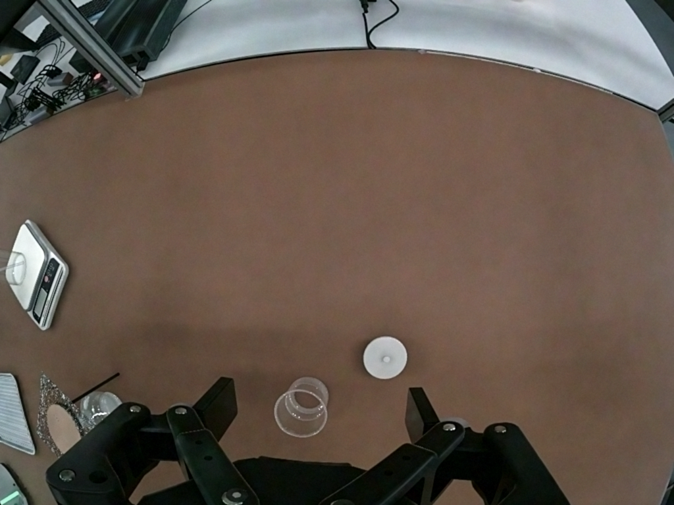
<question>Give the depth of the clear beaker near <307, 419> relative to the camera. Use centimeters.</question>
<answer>About 34.5 cm</answer>
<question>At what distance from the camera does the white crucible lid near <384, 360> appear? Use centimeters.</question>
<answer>About 33.6 cm</answer>
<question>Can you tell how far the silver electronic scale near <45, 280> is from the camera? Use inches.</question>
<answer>About 15.5 in</answer>
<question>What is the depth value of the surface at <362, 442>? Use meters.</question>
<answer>About 0.365 m</answer>
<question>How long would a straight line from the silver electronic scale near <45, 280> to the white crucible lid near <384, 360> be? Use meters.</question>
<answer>About 0.601 m</answer>
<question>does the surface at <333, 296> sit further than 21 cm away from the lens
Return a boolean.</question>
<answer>True</answer>
